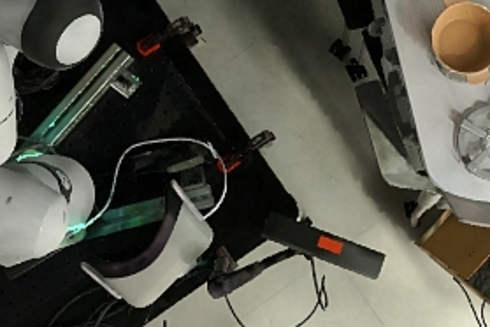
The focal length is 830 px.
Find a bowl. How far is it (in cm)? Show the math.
Pixel: (461, 50)
Endpoints: (452, 71), (481, 5)
Apparent size = √((481 − 452)² + (71 − 5)²) = 72 px
Physical size ≈ 11.9 cm
Depth = focal length × physical size ÷ apparent size = 830 × 11.9 ÷ 72 = 137.2 cm
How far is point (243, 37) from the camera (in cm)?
231.9
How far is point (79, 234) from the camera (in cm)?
147.7
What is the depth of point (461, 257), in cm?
193.3
